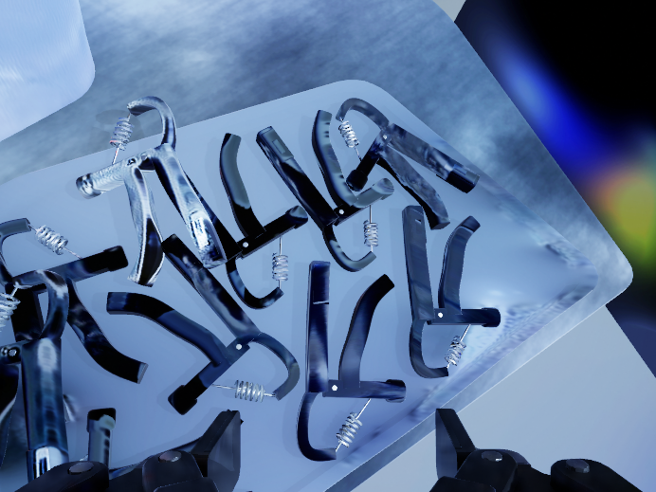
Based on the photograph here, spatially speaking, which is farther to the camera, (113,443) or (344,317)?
(344,317)

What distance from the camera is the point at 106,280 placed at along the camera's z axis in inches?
15.54

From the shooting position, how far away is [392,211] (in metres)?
0.468

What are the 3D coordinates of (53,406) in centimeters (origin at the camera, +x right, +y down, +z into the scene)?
(-17.3, 10.0, 33.2)

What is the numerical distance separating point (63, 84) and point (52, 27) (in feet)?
0.211

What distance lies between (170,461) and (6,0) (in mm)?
315

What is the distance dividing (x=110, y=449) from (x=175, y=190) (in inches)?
7.34

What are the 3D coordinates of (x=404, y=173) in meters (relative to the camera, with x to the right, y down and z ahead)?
(0.072, -0.068, 0.461)

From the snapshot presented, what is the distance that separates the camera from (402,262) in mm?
456

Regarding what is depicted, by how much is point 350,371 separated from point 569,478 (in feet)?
0.958

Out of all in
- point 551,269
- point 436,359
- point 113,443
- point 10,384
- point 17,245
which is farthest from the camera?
point 551,269

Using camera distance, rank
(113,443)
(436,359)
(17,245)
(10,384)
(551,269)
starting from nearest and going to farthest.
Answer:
(10,384) < (113,443) < (17,245) < (436,359) < (551,269)

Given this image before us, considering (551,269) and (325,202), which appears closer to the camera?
(325,202)

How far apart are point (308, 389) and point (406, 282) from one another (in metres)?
0.130

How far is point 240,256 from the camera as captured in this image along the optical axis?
0.420 metres

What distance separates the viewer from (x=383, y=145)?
1.523 ft

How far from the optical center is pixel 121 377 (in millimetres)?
363

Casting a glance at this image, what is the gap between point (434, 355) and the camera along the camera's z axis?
436 mm

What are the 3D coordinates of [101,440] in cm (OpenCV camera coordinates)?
(-14.9, 12.8, 34.9)

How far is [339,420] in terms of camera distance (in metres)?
0.403

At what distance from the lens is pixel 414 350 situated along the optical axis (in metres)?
0.416

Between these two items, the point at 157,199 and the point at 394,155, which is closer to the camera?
the point at 157,199

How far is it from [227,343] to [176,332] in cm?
4.1
